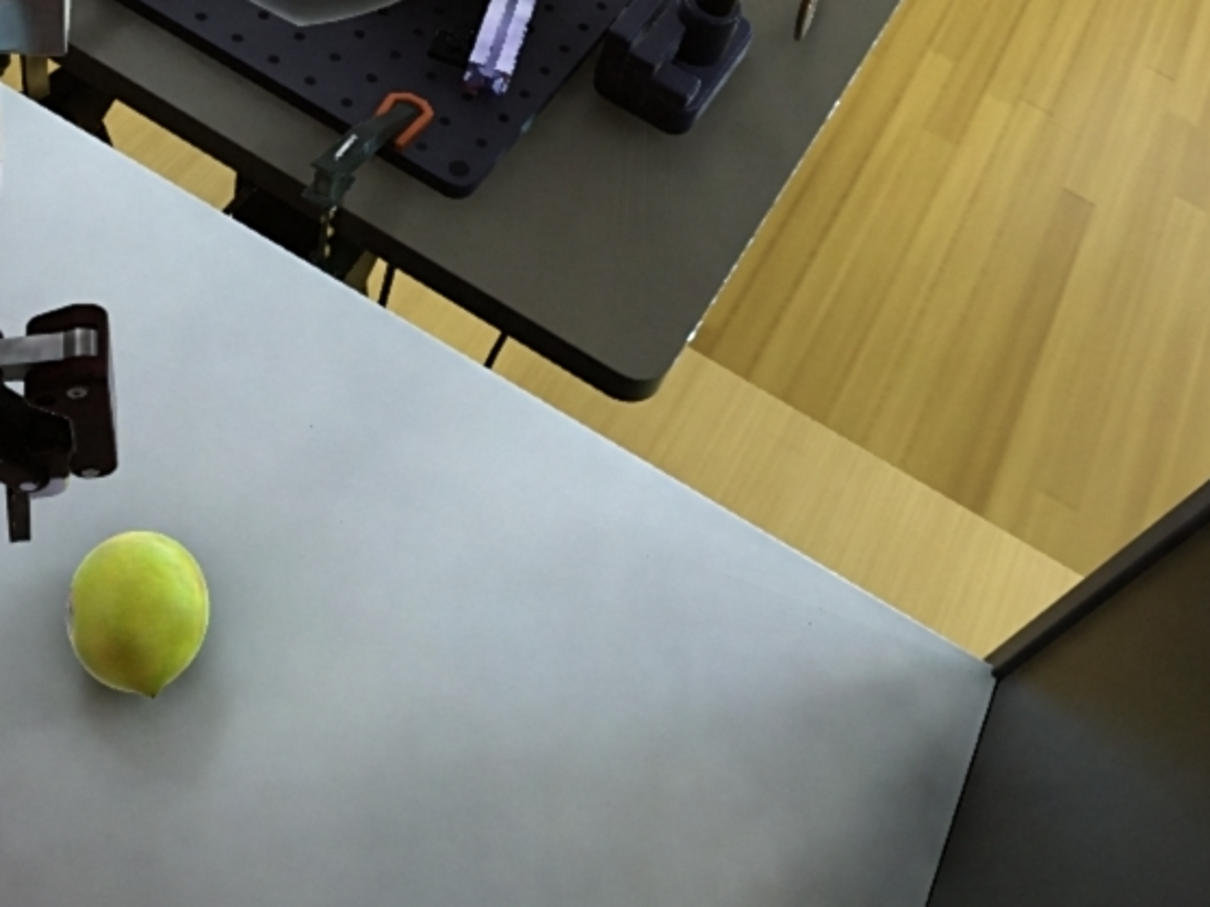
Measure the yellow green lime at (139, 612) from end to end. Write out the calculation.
Actual span ≈ 5.5 cm
Edge pixels: (73, 579), (201, 643)
Span in pixels = √((201 − 73)² + (643 − 579)²) = 143 px
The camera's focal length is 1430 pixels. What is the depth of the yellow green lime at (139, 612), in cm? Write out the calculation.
Depth = focal length × actual span ÷ span in pixels = 1430 × 5.5 ÷ 143 = 55.0 cm
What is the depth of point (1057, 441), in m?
1.915
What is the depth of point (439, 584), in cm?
63.2
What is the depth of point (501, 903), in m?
0.559
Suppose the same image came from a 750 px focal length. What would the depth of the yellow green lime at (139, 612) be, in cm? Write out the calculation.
Depth = focal length × actual span ÷ span in pixels = 750 × 5.5 ÷ 143 = 28.8 cm
